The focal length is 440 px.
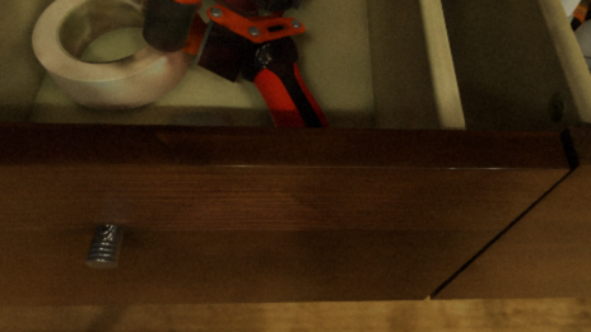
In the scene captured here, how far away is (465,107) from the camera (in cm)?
32.0

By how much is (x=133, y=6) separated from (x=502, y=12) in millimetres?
303

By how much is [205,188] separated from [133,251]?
0.088m

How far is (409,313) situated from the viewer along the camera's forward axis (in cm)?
103.9

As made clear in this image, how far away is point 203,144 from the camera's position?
0.489 feet

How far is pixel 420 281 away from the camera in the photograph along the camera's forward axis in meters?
0.283

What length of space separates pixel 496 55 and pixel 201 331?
96.4 centimetres

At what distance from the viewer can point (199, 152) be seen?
14.8cm

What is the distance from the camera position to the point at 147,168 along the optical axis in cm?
14.8

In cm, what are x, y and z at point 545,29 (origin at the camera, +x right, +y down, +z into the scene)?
(12.7, -6.9, 20.2)

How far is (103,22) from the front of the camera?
403mm

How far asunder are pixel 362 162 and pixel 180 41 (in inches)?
9.57

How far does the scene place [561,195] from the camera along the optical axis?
16.1 centimetres

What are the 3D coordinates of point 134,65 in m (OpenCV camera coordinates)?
(-0.117, -0.078, 0.345)

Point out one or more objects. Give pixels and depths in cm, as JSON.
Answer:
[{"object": "red packing tape gun", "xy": [291, 103], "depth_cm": 32.0}]
